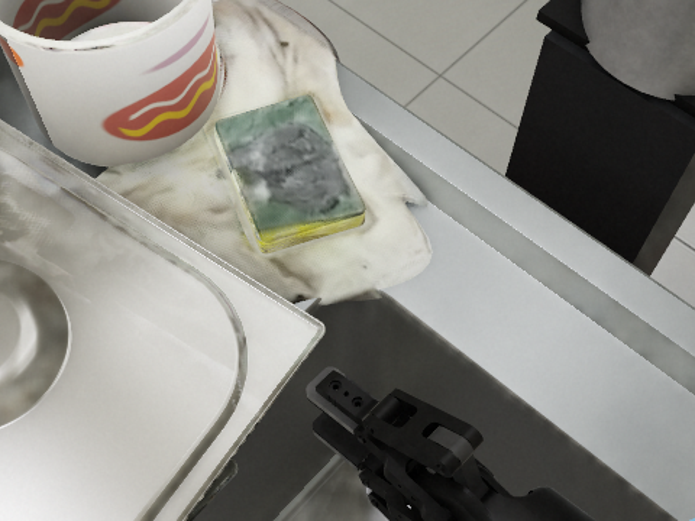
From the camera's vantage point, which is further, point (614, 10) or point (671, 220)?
point (671, 220)

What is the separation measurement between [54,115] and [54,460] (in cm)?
22.7

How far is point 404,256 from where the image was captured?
0.615m

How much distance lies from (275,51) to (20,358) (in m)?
0.291

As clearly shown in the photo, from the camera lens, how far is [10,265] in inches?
22.32

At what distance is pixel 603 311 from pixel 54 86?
36.7cm

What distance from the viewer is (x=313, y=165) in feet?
2.056

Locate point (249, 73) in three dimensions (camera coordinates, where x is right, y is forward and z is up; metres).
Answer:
(-0.070, 0.682, 0.135)

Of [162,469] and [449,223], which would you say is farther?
[449,223]

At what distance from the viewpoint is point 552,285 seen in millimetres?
610

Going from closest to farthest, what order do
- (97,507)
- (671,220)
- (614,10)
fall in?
(97,507) → (614,10) → (671,220)

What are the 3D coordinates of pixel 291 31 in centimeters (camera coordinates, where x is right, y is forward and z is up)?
(-4.1, 69.6, 16.8)

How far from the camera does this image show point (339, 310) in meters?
0.630

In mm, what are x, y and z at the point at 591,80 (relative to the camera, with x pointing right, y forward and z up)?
(184, 720, 136)

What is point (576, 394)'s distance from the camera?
57.5cm

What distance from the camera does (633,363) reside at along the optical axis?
1.921 ft

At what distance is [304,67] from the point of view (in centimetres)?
67.9

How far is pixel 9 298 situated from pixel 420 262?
9.96 inches

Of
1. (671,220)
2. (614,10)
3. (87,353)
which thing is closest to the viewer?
(87,353)

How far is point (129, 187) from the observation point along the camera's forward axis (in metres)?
0.637

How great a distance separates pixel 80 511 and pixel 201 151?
0.262 meters

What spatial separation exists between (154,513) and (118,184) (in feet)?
0.765

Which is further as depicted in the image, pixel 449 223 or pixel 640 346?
pixel 449 223
